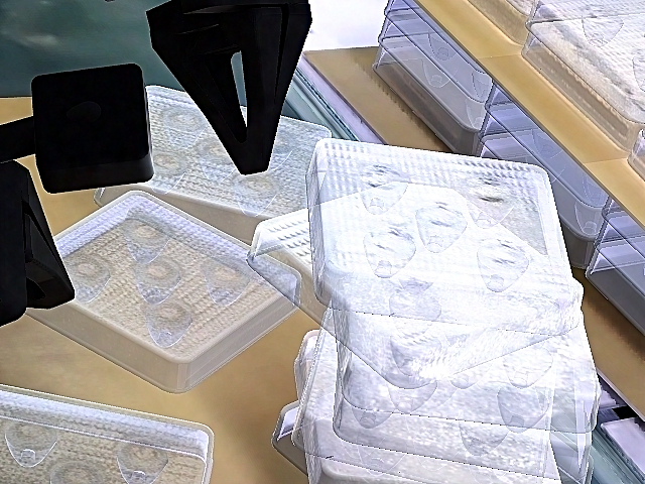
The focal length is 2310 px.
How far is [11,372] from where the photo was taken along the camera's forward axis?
3.273 feet

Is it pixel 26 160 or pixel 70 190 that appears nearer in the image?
pixel 70 190

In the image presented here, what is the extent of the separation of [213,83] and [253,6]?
53 mm

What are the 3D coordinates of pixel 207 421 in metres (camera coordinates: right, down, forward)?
(-0.050, 0.077, 0.993)

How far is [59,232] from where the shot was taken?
3.591 ft

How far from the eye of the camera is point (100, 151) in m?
0.847

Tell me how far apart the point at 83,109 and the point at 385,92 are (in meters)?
0.427

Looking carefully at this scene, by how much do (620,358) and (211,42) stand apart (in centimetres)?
24.1

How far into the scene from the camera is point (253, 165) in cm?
108.3

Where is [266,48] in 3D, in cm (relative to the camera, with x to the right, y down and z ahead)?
(-2.6, -8.8, 106.1)

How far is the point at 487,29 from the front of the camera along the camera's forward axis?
1187mm

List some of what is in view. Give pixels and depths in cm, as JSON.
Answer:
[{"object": "clear plastic tray", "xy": [557, 402], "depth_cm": 90.9}]

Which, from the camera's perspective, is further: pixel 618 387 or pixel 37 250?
pixel 618 387

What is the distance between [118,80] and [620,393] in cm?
31.6

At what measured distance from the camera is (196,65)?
109.1 cm

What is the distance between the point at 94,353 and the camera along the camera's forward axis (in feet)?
3.345

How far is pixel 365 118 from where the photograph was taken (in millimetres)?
1233
